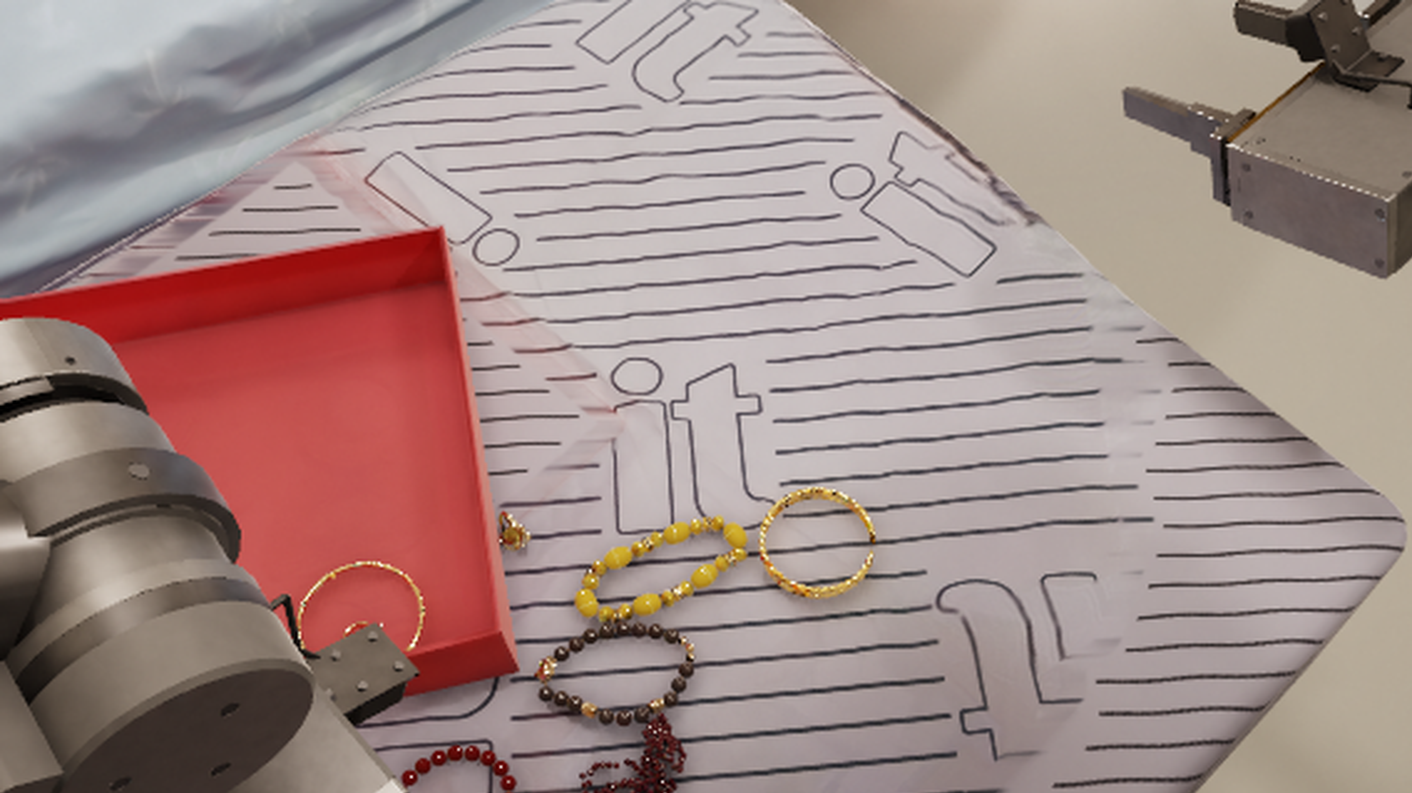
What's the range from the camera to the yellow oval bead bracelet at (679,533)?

76 centimeters

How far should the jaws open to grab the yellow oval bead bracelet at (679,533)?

4 centimeters

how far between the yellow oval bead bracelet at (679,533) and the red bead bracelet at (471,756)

15 centimeters

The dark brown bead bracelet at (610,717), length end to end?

7 centimeters

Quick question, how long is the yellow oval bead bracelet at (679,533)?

9 centimeters

